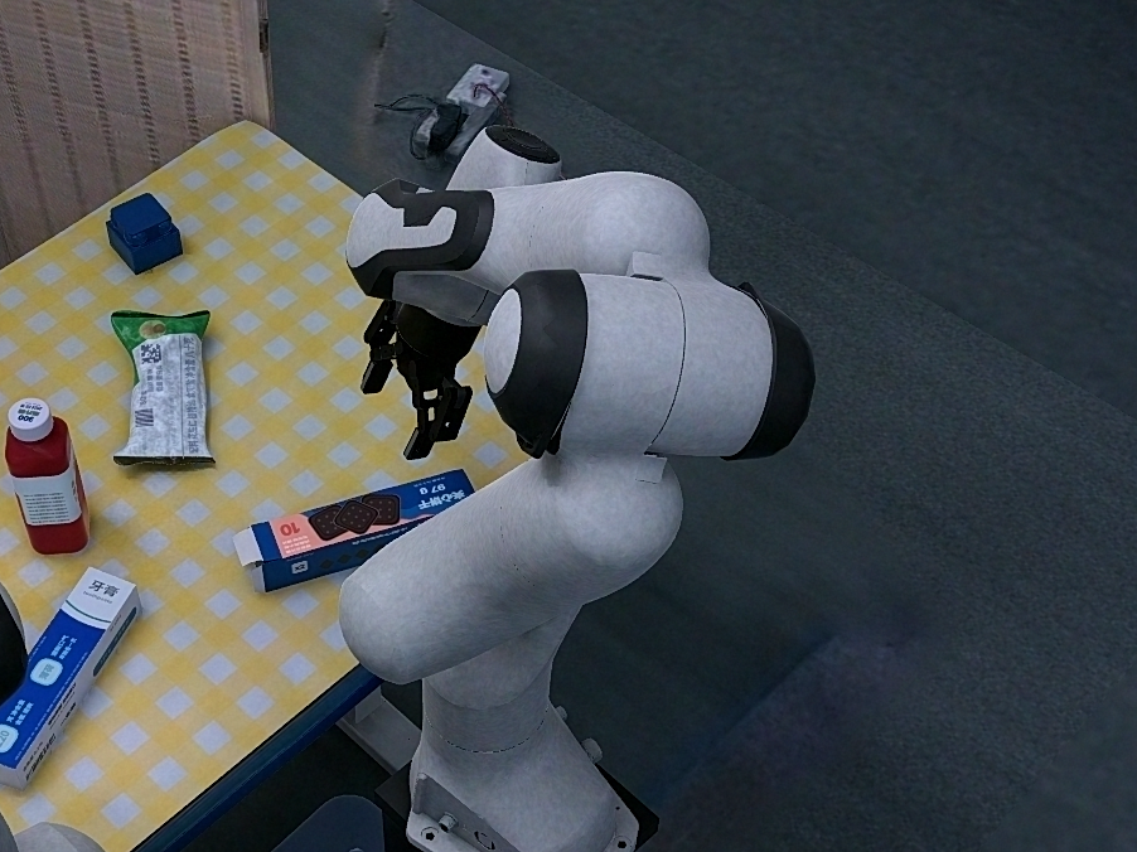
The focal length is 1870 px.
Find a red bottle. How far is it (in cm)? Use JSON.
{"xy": [67, 531], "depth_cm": 189.8}
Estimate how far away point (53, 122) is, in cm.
251.8
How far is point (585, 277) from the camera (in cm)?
118.0
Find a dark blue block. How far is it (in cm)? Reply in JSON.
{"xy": [140, 223], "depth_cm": 215.7}
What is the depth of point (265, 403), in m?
2.062
